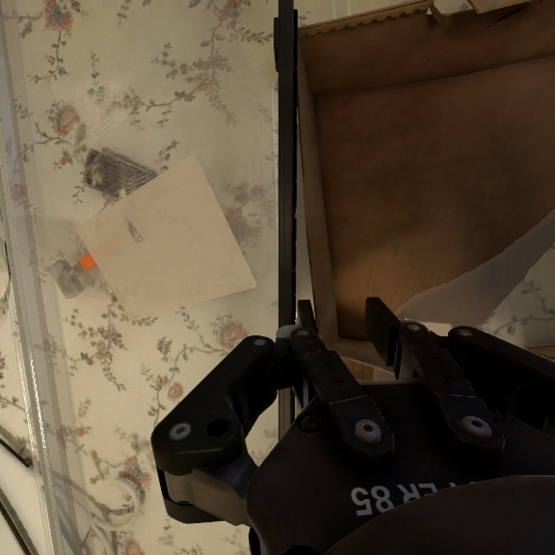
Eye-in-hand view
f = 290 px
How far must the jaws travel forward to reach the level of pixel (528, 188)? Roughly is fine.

5 inches

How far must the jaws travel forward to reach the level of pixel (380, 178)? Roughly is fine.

6 inches

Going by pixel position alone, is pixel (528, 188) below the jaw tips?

No

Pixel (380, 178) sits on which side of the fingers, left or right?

Right

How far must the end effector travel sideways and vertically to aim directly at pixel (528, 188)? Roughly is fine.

Right by 8 inches, up by 3 inches

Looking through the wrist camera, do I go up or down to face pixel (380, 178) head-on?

Up

